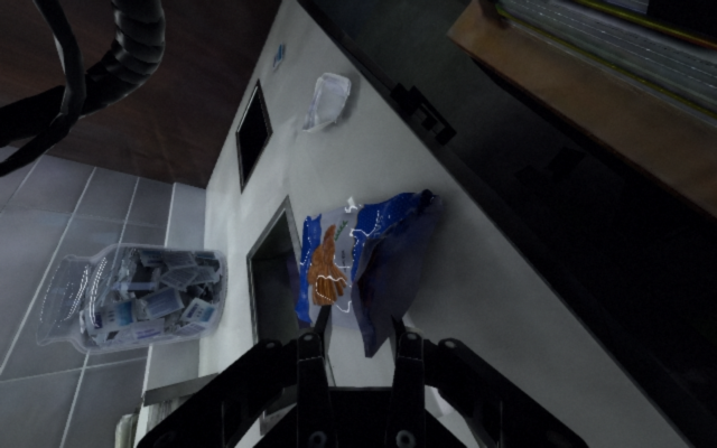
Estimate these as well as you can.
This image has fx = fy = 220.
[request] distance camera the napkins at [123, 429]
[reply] 16.8 inches
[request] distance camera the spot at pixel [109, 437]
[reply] 17.3 inches
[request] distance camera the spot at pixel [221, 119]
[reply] 29.5 inches
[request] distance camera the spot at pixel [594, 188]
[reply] 28.5 inches
